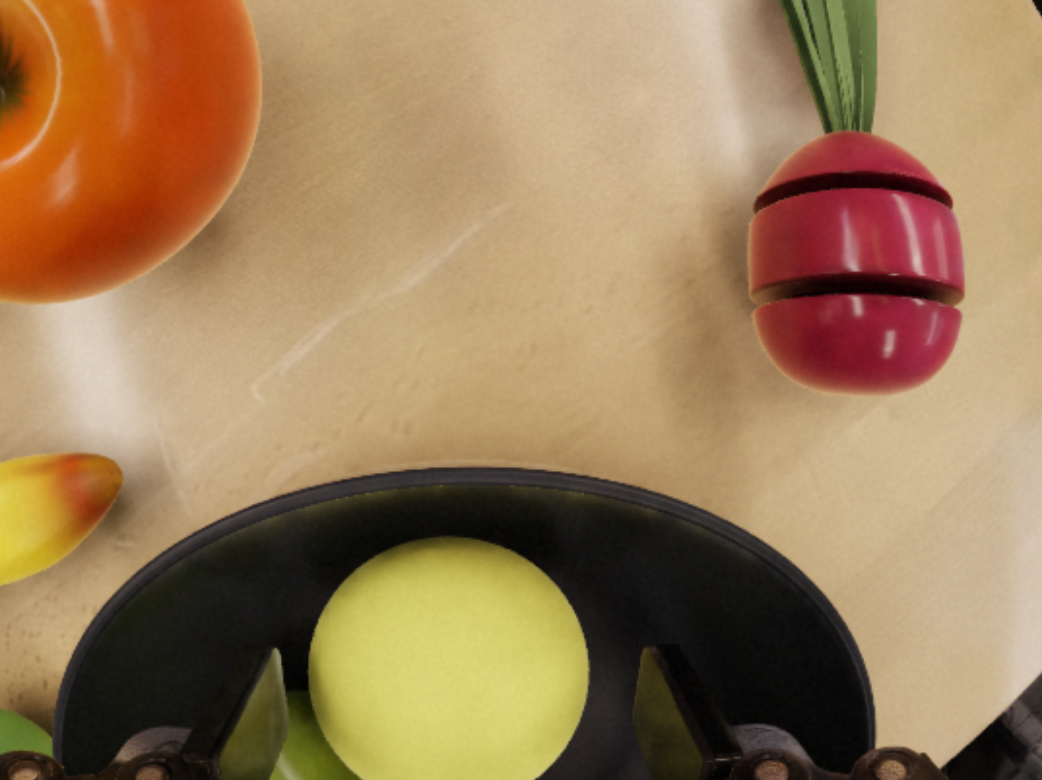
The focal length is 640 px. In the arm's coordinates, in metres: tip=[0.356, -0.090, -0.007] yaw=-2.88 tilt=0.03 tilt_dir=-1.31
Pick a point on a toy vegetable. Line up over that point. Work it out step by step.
Toy vegetable: pixel (827, 24)
Spot straight below the gripper: (457, 609)
Error right in the image ~ 0.090 m
Error up in the image ~ 0.148 m
Image right, in the arm's axes = (cos(yaw), sin(yaw)) = (cos(-2.88), sin(-2.88)) = (-0.966, -0.259)
Image up, in the arm's axes = (-sin(yaw), cos(yaw)) = (0.259, -0.966)
Move = error right * image right + error up * image up = 0.090 * (-0.966, -0.259) + 0.148 * (0.259, -0.966) = (-0.049, -0.166) m
Target = tip + move = (0.356, -0.090) + (-0.049, -0.166) = (0.307, -0.256) m
Length of the move = sqrt((-0.049)**2 + (-0.166)**2) = 0.173 m
Lined up to begin with (within 0.02 m)? 0.173 >= 0.02, so no
